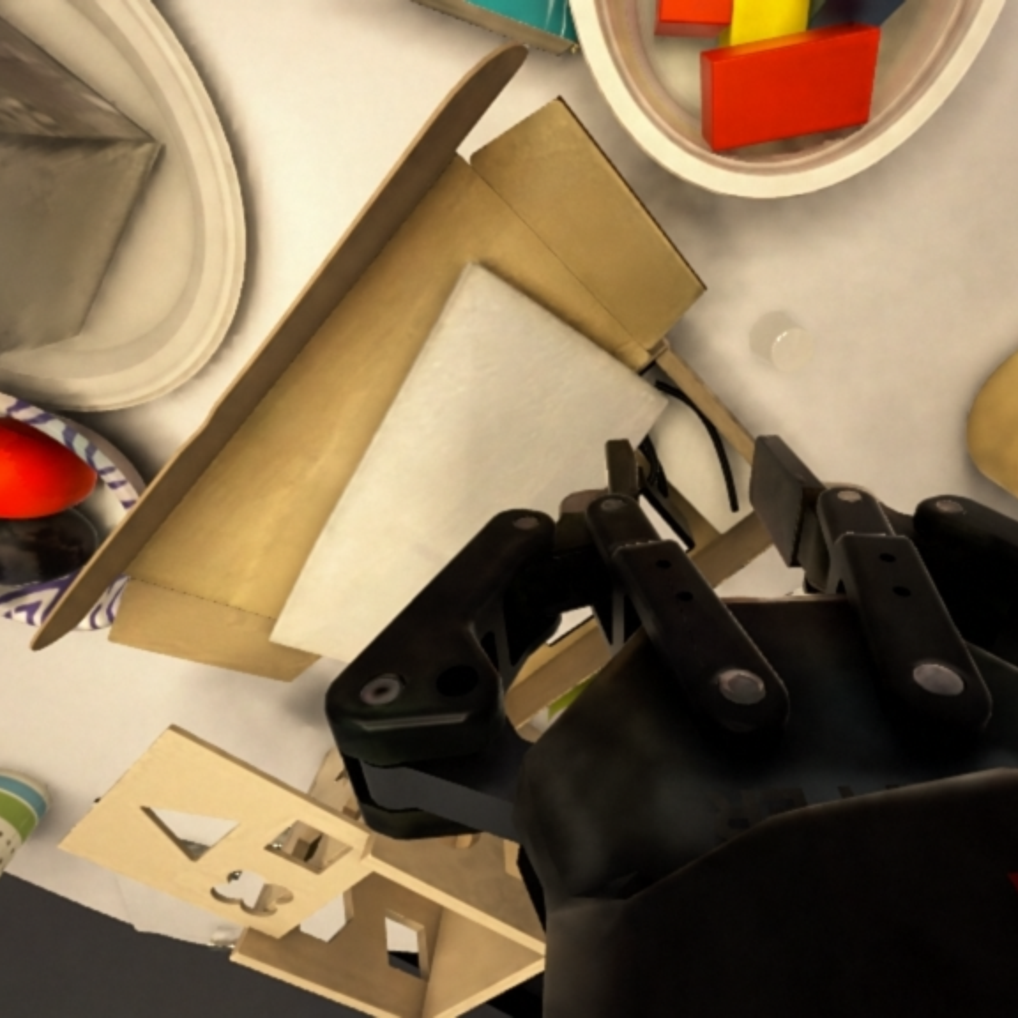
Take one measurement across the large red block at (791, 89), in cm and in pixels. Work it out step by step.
Actual size ≈ 3.8 cm
Edges: (782, 35), (800, 135)
Size in pixels = √((800 − 782)² + (135 − 35)²) = 102 px
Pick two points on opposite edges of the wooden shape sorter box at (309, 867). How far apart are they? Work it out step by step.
Actual size ≈ 25.1 cm
Edges: (128, 770), (521, 980)
Size in pixels = √((521 − 128)² + (980 − 770)²) = 446 px
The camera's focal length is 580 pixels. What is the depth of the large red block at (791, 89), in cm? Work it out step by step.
Depth = focal length × actual size / size in pixels = 580 × 3.8 / 102 = 21.6 cm
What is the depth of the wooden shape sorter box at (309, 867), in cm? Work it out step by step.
Depth = focal length × actual size / size in pixels = 580 × 25.1 / 446 = 32.6 cm
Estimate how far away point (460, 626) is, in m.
0.090
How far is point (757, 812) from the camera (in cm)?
6.5
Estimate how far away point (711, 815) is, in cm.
6.5
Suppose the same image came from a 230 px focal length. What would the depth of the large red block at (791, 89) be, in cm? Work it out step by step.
Depth = focal length × actual size / size in pixels = 230 × 3.8 / 102 = 8.6 cm
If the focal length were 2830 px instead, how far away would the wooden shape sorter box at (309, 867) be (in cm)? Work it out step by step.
Depth = focal length × actual size / size in pixels = 2830 × 25.1 / 446 = 159.3 cm
